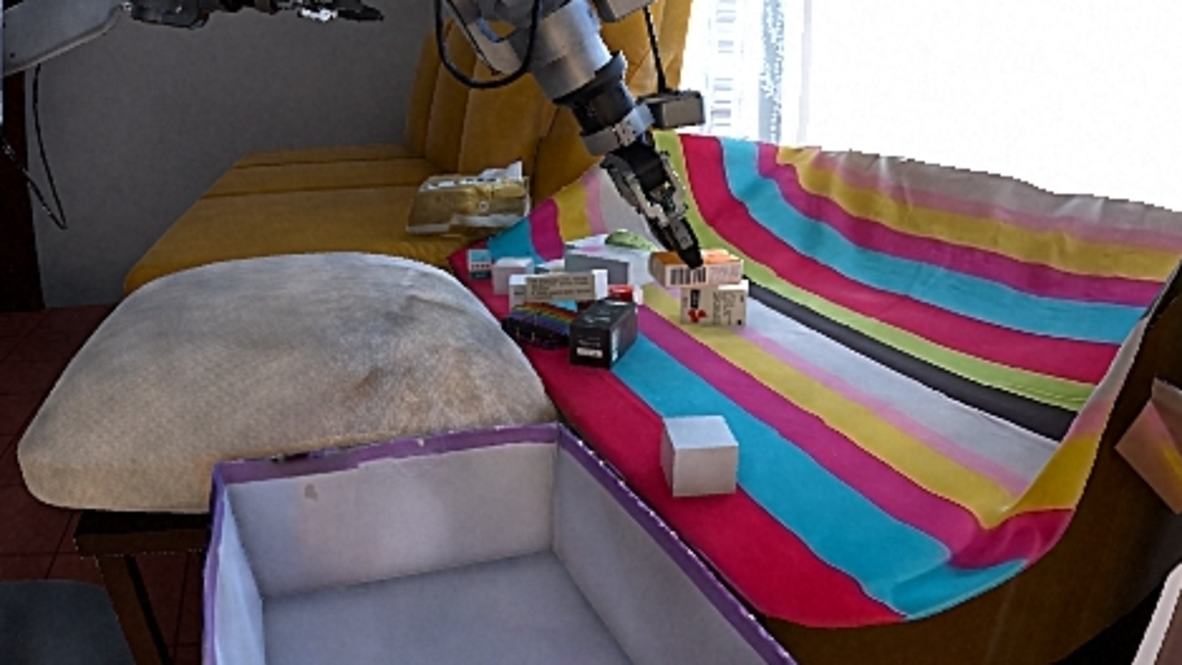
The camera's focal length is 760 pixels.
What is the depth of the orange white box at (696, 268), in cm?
66.5
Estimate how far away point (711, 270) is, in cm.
65.3
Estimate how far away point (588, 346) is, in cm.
65.2
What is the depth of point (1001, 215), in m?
0.874
